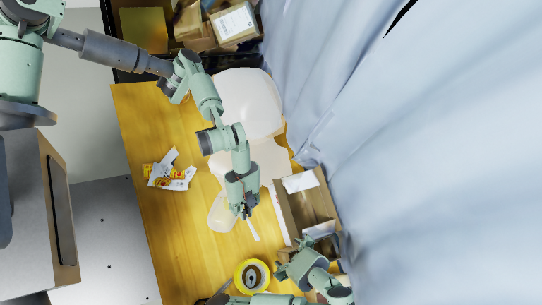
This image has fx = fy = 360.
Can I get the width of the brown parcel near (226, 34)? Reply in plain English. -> Maybe 0.16 metres.
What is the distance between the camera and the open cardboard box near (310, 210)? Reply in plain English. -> Close to 1.30 metres.
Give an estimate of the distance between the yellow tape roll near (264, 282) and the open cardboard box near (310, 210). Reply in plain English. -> Just about 0.30 metres.
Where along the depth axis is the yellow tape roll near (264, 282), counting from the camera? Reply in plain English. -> 1.16 metres or so.
